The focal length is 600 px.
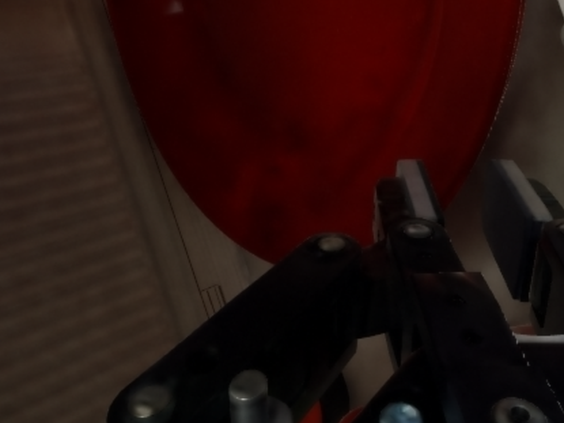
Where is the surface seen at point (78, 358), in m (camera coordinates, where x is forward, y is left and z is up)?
(0.332, 0.105, -0.076)

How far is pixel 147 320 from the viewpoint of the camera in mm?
355

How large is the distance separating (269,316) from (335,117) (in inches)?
6.94

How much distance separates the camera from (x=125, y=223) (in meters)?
0.36

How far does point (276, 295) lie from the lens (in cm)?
10.4

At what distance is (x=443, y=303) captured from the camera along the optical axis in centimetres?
9.2

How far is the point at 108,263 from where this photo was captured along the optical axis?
0.35m

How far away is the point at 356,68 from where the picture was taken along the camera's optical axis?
0.24 m

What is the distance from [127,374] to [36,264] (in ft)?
0.25

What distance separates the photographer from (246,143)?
0.31 metres

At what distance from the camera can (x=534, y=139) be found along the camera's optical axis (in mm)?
200

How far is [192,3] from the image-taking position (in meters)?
0.32

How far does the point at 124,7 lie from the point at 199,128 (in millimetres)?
83

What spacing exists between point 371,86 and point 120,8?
174 mm

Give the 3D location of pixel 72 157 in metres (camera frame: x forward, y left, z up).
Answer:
(0.348, 0.117, 0.032)

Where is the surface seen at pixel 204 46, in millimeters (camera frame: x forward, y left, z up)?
(327, 42, 91)
